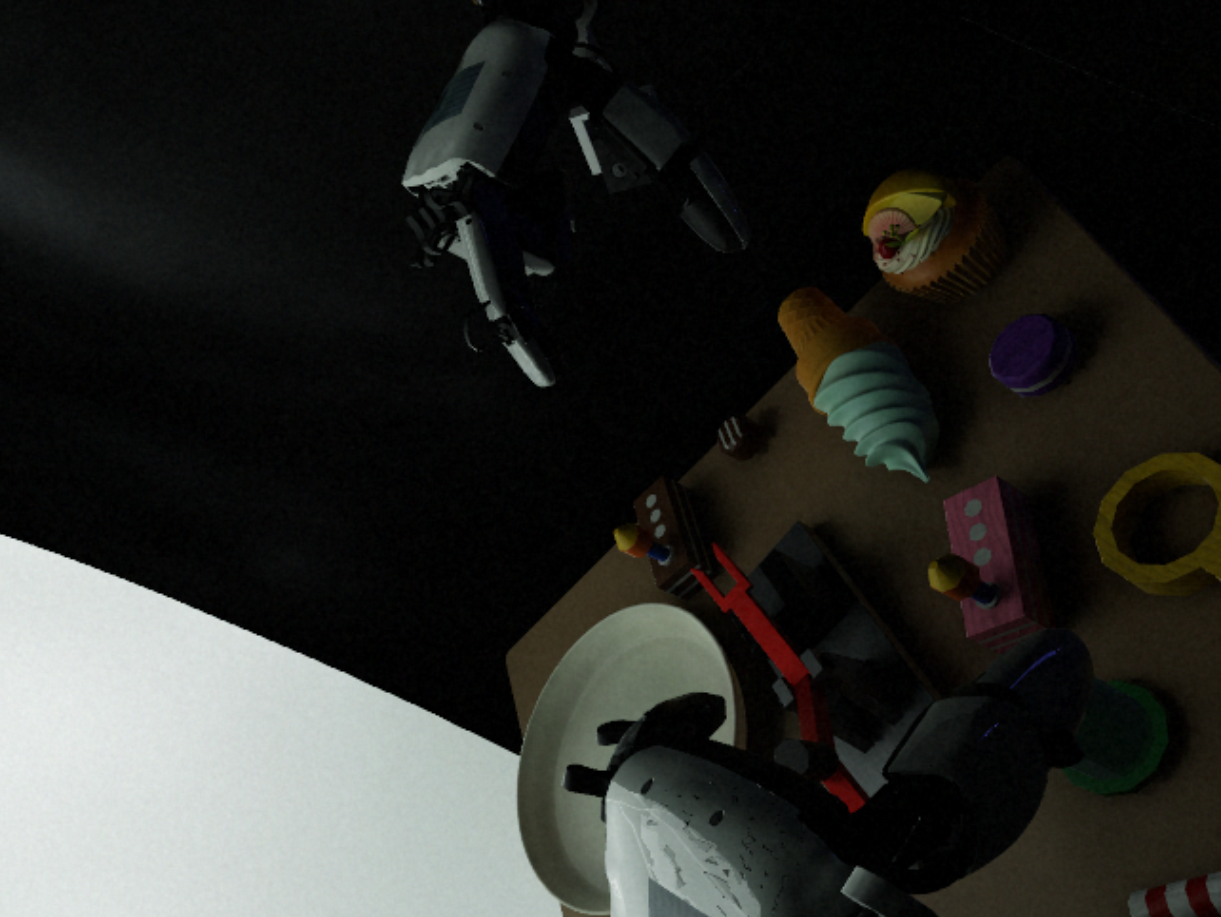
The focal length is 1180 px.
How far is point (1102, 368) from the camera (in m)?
0.584
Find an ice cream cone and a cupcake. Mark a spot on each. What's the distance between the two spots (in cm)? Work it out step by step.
Ice cream cone: pixel (883, 423), depth ≈ 63.8 cm
Cupcake: pixel (959, 234), depth ≈ 63.3 cm
Gap across the image ≈ 10.7 cm
Depth gap = 63.8 - 63.3 = 0.5 cm
Straight-line distance = √(gap across the image² + depth gap²) = √(10.7² + 0.5²) = 10.7 cm
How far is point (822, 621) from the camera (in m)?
0.643
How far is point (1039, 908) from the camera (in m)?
0.524
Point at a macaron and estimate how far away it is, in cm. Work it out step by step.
Location: (1029, 343)
Opposite edges: (1004, 330), (1063, 380)
Span in pixels = √((1063 - 1004)² + (380 - 330)²) = 77 px
True span ≈ 4.0 cm
Distance = focal length × true span / span in pixels = 1180 × 4.0 / 77 = 61.3 cm
